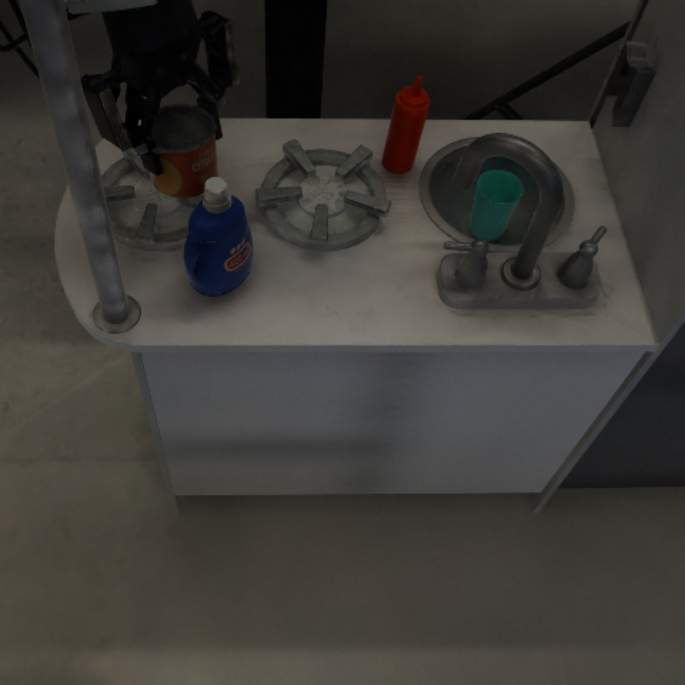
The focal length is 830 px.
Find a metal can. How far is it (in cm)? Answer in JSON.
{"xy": [194, 164], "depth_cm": 73.6}
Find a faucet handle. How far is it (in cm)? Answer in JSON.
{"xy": [584, 260], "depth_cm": 77.0}
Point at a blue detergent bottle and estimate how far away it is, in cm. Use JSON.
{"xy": [213, 239], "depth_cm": 72.5}
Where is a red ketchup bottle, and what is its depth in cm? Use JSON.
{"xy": [403, 139], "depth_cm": 84.8}
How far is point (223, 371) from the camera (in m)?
0.822
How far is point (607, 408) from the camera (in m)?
0.903
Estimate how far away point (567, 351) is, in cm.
79.0
